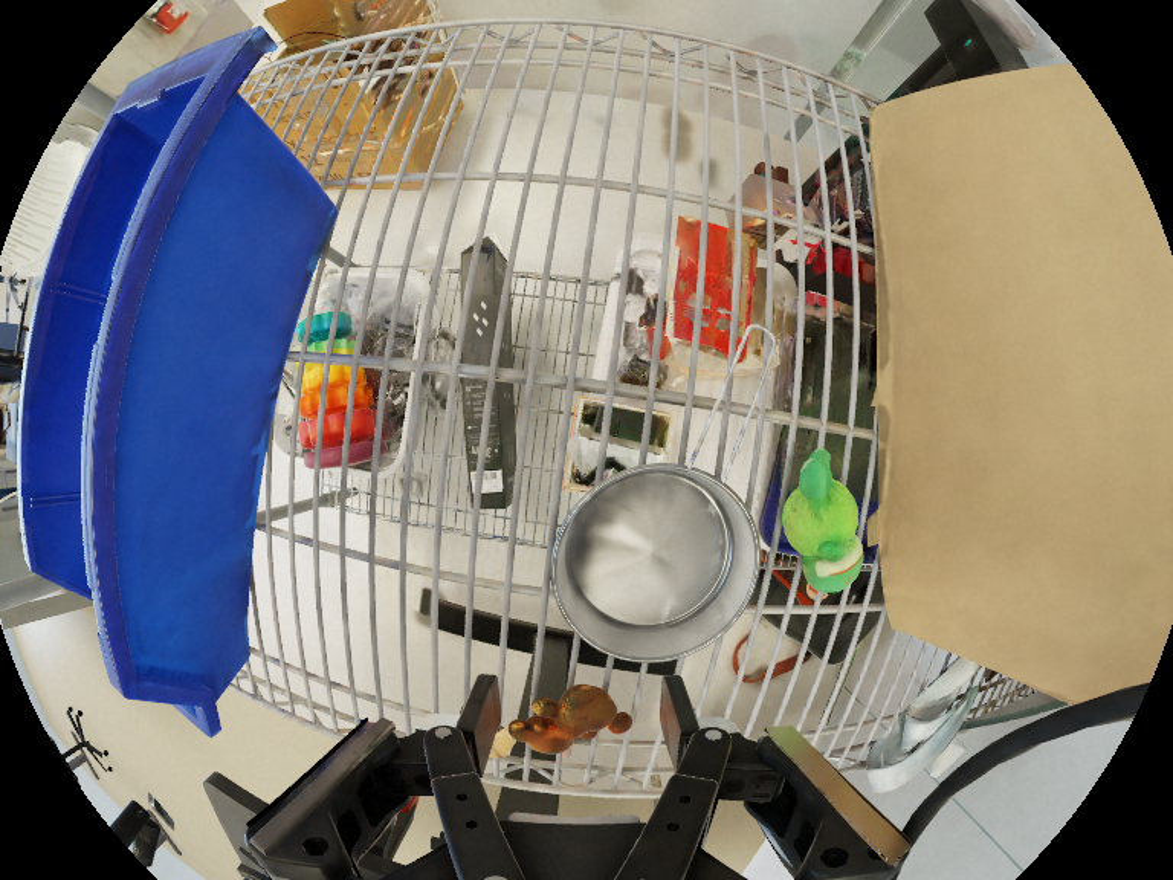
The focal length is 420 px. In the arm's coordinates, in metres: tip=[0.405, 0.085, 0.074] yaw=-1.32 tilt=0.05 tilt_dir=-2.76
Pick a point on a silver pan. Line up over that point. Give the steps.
Silver pan: at (654, 549)
Spot straight below the gripper: (580, 618)
Gap right in the picture ≈ 0.037 m
Gap up in the picture ≈ 0.040 m
Picture right, in the arm's axes = (cos(yaw), sin(yaw)) = (cos(-1.32), sin(-1.32)) = (0.248, -0.969)
Picture up, in the arm's axes = (-sin(yaw), cos(yaw)) = (0.969, 0.248)
Move = gap right · picture right + gap up · picture up = 0.037 · (0.248, -0.969) + 0.040 · (0.969, 0.248) = (0.048, -0.026) m
Target = tip + move = (0.405, 0.085) + (0.048, -0.026) = (0.453, 0.059) m
Length of the move = √(0.048² + (-0.026)²) = 0.055 m
Lined up to begin with (within 0.02 m)? 0.055 ≥ 0.02, so no
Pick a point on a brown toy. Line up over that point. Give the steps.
Brown toy: at (582, 706)
Spot straight below the gripper: (580, 618)
Gap right in the picture ≈ 0.001 m
Gap up in the picture ≈ -0.041 m
Picture right, in the arm's axes = (cos(yaw), sin(yaw)) = (cos(-1.32), sin(-1.32)) = (0.248, -0.969)
Picture up, in the arm's axes = (-sin(yaw), cos(yaw)) = (0.969, 0.248)
Move = gap right · picture right + gap up · picture up = 0.001 · (0.248, -0.969) + (-0.041) · (0.969, 0.248) = (-0.039, -0.011) m
Target = tip + move = (0.405, 0.085) + (-0.039, -0.011) = (0.366, 0.074) m
Length of the move = √((-0.039)² + (-0.011)²) = 0.041 m
Lined up to begin with (within 0.02 m)? 0.041 ≥ 0.02, so no
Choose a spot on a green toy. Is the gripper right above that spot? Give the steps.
Green toy: at (824, 517)
Spot straight below the gripper: (580, 618)
Gap right in the picture ≈ 0.116 m
Gap up in the picture ≈ 0.059 m
Picture right, in the arm's axes = (cos(yaw), sin(yaw)) = (cos(-1.32), sin(-1.32)) = (0.248, -0.969)
Picture up, in the arm's axes = (-sin(yaw), cos(yaw)) = (0.969, 0.248)
Move = gap right · picture right + gap up · picture up = 0.116 · (0.248, -0.969) + 0.059 · (0.969, 0.248) = (0.086, -0.098) m
Target = tip + move = (0.405, 0.085) + (0.086, -0.098) = (0.491, -0.013) m
Length of the move = √(0.086² + (-0.098)²) = 0.130 m
Lined up (within 0.02 m)? 0.130 ≥ 0.02, so no
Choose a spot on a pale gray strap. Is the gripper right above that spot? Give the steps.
Pale gray strap: at (932, 752)
Spot straight below the gripper: (580, 618)
Gap right in the picture ≈ 0.284 m
Gap up in the picture ≈ -0.157 m
Picture right, in the arm's axes = (cos(yaw), sin(yaw)) = (cos(-1.32), sin(-1.32)) = (0.248, -0.969)
Picture up, in the arm's axes = (-sin(yaw), cos(yaw)) = (0.969, 0.248)
Move = gap right · picture right + gap up · picture up = 0.284 · (0.248, -0.969) + (-0.157) · (0.969, 0.248) = (-0.082, -0.314) m
Target = tip + move = (0.405, 0.085) + (-0.082, -0.314) = (0.323, -0.229) m
Length of the move = √((-0.082)² + (-0.314)²) = 0.325 m
Lined up (within 0.02 m)? 0.325 ≥ 0.02, so no
